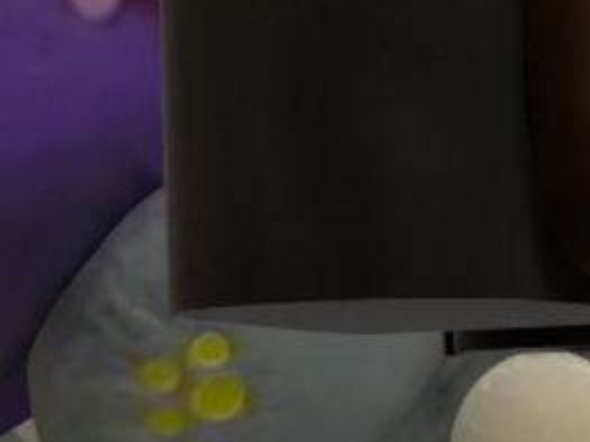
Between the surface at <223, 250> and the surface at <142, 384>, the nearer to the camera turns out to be the surface at <223, 250>.
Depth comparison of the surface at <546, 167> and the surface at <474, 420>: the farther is the surface at <474, 420>.
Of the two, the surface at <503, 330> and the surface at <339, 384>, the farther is the surface at <339, 384>.
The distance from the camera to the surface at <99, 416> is 82.0 cm.
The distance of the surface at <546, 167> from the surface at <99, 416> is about 78.2 cm.
